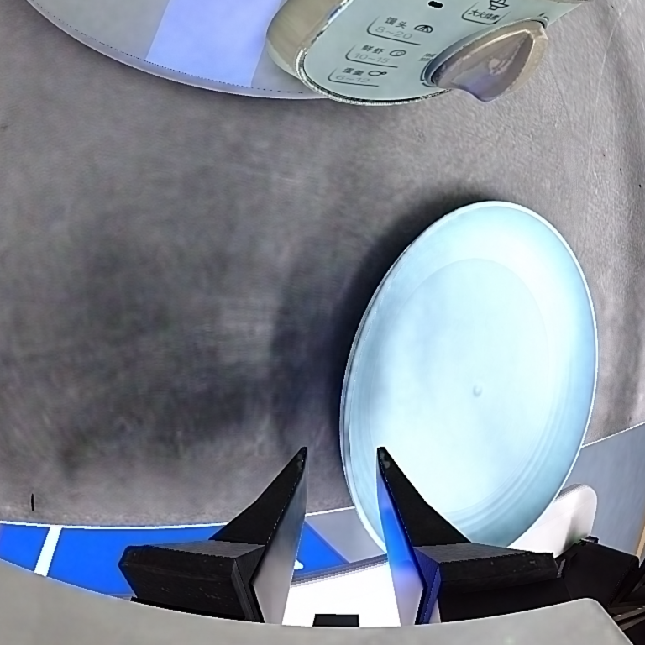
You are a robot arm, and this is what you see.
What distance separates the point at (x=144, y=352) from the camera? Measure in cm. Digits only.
14.9
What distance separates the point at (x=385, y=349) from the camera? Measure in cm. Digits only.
19.3
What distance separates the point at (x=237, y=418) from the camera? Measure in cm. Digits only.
16.7
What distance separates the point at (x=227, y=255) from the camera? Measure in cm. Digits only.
16.2
